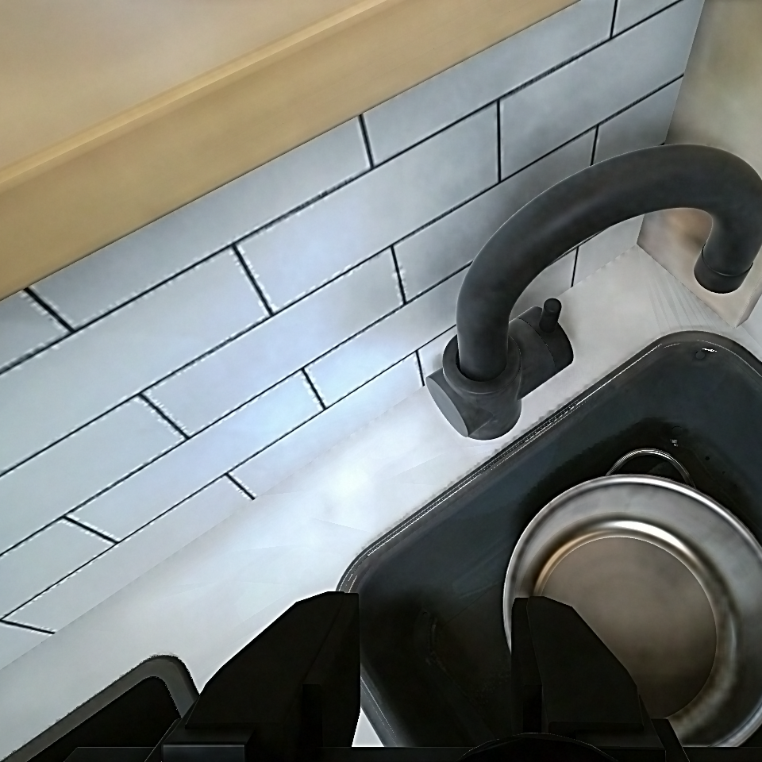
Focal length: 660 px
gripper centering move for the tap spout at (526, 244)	right by 3 cm, up by 9 cm
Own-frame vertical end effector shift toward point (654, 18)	up
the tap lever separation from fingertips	19 cm
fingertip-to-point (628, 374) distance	22 cm
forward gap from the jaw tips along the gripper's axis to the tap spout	9 cm
